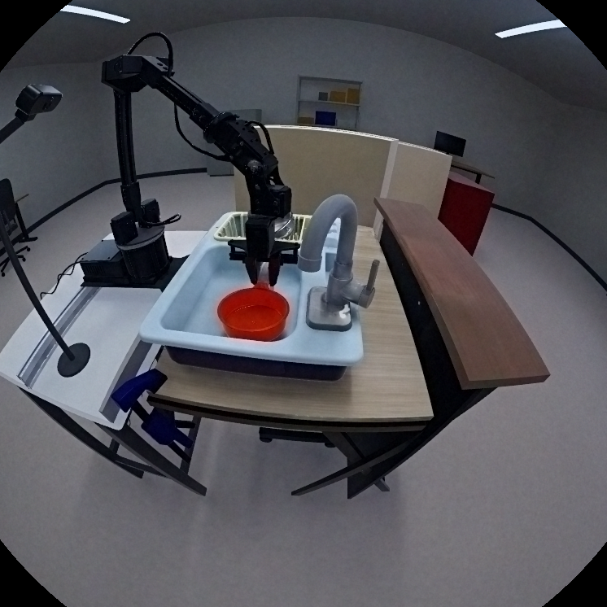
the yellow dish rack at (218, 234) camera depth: 0.46 meters
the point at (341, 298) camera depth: 0.31 meters
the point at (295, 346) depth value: 0.28 meters
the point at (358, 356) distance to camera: 0.27 meters
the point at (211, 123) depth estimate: 0.24 meters
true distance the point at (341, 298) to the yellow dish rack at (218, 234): 0.28 meters
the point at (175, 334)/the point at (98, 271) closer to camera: the point at (175, 334)
